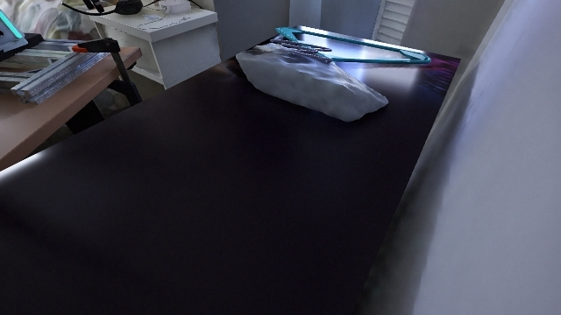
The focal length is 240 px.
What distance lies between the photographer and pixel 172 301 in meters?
0.20

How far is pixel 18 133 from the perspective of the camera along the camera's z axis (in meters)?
0.44

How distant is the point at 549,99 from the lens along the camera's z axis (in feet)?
0.50

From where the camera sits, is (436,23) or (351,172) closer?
(351,172)

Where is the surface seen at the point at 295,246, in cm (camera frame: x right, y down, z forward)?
(1.5, 8.7, 23.4)

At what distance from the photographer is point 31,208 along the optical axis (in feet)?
0.88

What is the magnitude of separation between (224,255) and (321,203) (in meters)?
0.12

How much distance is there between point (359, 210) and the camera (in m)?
0.26

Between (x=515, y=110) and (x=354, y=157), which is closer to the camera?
(x=515, y=110)

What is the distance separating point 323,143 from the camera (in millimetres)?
338

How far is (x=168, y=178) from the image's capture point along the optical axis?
297 mm

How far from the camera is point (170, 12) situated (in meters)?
1.06

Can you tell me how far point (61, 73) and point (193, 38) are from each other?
2.097 ft

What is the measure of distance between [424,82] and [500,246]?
414 mm

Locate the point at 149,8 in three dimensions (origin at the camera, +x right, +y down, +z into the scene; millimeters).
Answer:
(-623, -711, 1136)

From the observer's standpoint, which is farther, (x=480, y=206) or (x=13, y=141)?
(x=13, y=141)

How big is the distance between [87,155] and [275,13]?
5.125ft
